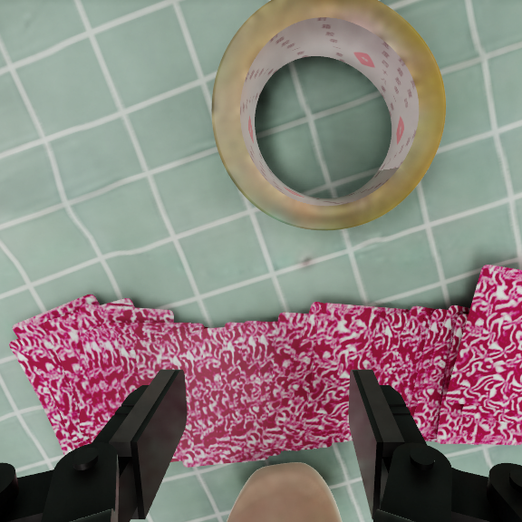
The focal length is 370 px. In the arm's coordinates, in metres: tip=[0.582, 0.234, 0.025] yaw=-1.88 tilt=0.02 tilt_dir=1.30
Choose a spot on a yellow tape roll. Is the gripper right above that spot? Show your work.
Yellow tape roll: at (352, 24)
Where the gripper would land: (281, 296)
Offset right in the picture ≈ 0.031 m
Offset up in the picture ≈ 0.132 m
Picture right, in the arm's axes = (cos(yaw), sin(yaw)) = (cos(-1.88), sin(-1.88)) = (-0.304, -0.953)
Picture up, in the arm's axes = (-sin(yaw), cos(yaw)) = (0.953, -0.304)
Move = offset right × picture right + offset up × picture up = 0.031 × (-0.304, -0.953) + 0.132 × (0.953, -0.304) = (0.116, -0.070) m
Goal = tip + move = (0.582, 0.234) + (0.116, -0.070) = (0.698, 0.164) m
Distance to move = √(0.116² + (-0.070)²) = 0.135 m
Lined up (within 0.02 m)? 0.135 ≥ 0.02, so no
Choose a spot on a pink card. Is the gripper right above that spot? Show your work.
Pink card: at (514, 434)
Where the gripper would land: (281, 296)
Offset right in the picture ≈ 0.148 m
Offset up in the picture ≈ -0.087 m
Picture right, in the arm's axes = (cos(yaw), sin(yaw)) = (cos(-1.88), sin(-1.88)) = (-0.304, -0.953)
Picture up, in the arm's axes = (-sin(yaw), cos(yaw)) = (0.953, -0.304)
Move = offset right × picture right + offset up × picture up = 0.148 × (-0.304, -0.953) + (-0.087) × (0.953, -0.304) = (-0.128, -0.115) m
Goal = tip + move = (0.582, 0.234) + (-0.128, -0.115) = (0.454, 0.119) m
Distance to move = √((-0.128)² + (-0.115)²) = 0.172 m
Lined up (within 0.02 m)? 0.172 ≥ 0.02, so no
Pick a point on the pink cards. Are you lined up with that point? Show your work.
Pink cards: at (44, 359)
Where the gripper would land: (281, 296)
Offset right in the picture ≈ -0.151 m
Offset up in the picture ≈ -0.043 m
Picture right, in the arm's axes = (cos(yaw), sin(yaw)) = (cos(-1.88), sin(-1.88)) = (-0.304, -0.953)
Picture up, in the arm's axes = (-sin(yaw), cos(yaw)) = (0.953, -0.304)
Move = offset right × picture right + offset up × picture up = -0.151 × (-0.304, -0.953) + (-0.043) × (0.953, -0.304) = (0.005, 0.157) m
Goal = tip + move = (0.582, 0.234) + (0.005, 0.157) = (0.587, 0.391) m
Distance to move = √(0.005² + 0.157²) = 0.157 m
Lined up (within 0.02 m)? 0.157 ≥ 0.02, so no
